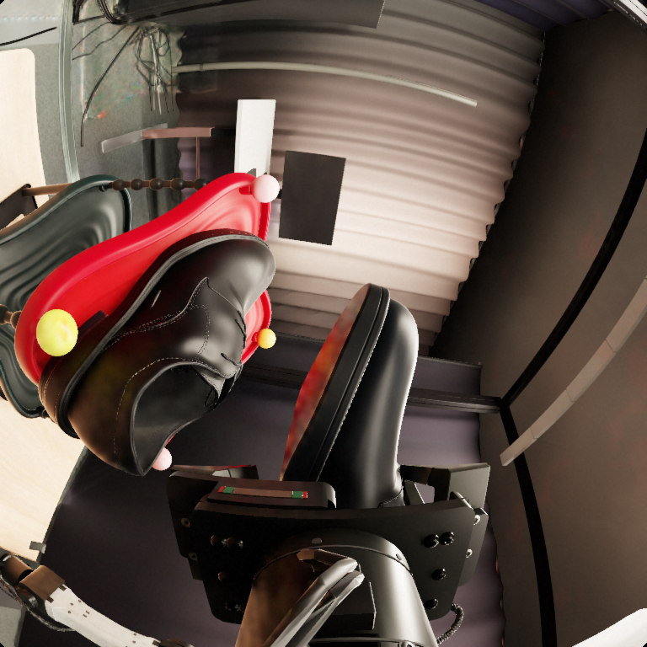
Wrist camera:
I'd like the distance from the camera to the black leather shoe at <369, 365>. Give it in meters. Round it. The black leather shoe at <369, 365> sits about 0.14 meters away.
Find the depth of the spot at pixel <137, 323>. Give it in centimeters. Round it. The spot at pixel <137, 323> sits about 20 centimeters away.
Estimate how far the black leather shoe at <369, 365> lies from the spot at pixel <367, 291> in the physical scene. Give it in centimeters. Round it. Approximately 4 centimeters.
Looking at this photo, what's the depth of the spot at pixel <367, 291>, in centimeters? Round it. Maybe 15 centimeters.
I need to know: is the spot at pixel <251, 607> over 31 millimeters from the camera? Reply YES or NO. YES.
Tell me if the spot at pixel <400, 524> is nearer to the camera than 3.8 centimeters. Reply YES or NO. NO.
